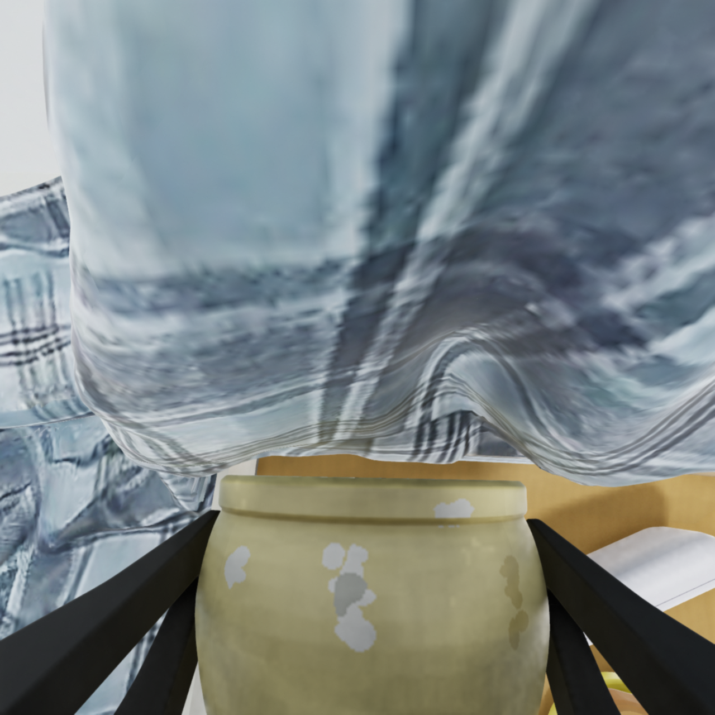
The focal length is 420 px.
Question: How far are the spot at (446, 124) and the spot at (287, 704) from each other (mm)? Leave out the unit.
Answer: 75

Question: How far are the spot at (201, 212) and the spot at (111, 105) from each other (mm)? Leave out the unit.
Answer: 7

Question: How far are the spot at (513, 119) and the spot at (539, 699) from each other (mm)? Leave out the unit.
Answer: 92

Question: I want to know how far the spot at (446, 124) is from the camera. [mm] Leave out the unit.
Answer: 22

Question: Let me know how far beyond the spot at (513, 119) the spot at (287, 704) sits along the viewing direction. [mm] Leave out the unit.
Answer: 38

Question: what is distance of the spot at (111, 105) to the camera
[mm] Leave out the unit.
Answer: 22

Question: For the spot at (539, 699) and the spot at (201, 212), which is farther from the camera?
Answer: spot at (539, 699)

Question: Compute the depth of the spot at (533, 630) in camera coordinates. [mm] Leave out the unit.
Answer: 70

